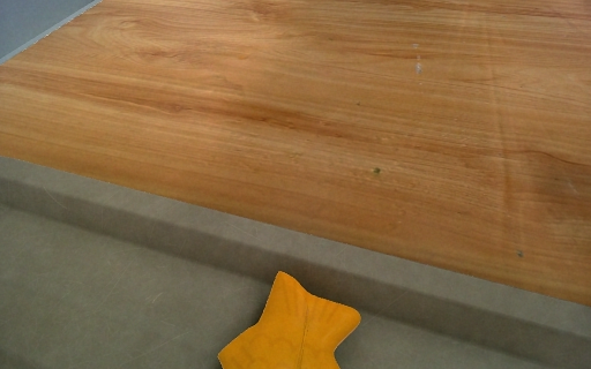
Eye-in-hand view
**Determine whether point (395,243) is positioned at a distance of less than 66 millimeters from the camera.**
No.

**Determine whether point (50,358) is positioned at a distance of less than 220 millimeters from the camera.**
Yes.

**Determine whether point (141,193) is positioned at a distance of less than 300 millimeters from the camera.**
Yes.

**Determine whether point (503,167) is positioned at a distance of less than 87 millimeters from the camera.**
No.

